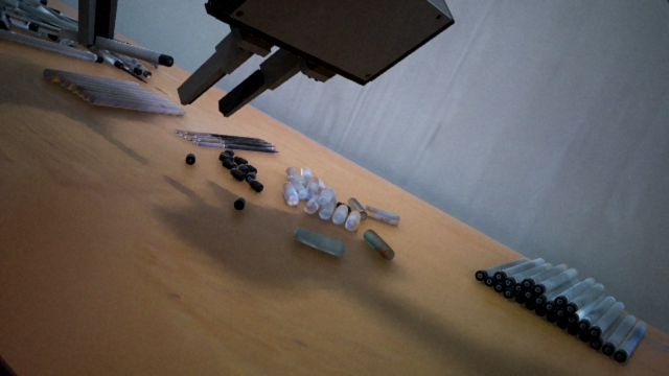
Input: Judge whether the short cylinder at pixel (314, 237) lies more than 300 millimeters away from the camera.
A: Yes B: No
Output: A
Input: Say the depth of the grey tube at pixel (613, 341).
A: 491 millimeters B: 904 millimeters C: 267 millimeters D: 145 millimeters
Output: A
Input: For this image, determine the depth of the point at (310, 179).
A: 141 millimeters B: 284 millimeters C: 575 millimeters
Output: C
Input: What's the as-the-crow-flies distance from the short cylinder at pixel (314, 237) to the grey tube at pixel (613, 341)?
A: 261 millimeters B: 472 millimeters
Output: A
